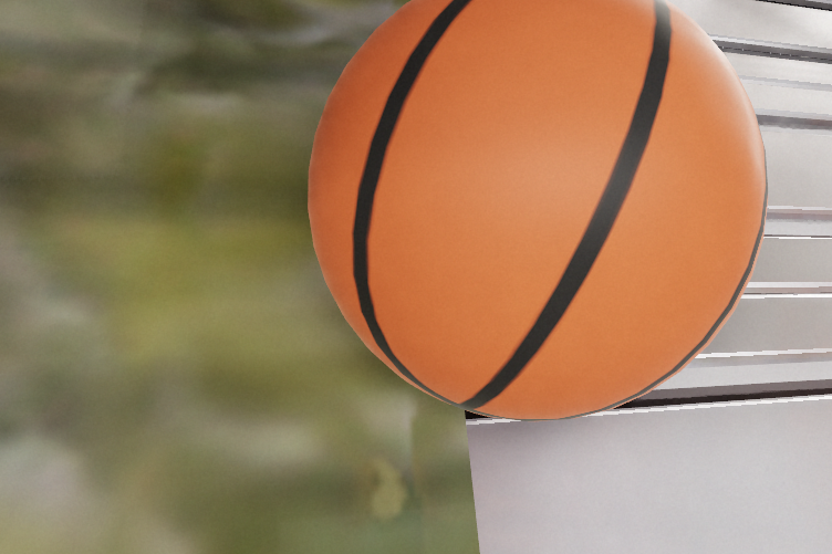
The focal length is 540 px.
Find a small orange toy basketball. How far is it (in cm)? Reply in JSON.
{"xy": [605, 173], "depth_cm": 4.9}
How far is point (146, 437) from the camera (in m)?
0.078
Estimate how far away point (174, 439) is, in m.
0.078
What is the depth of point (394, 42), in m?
0.058
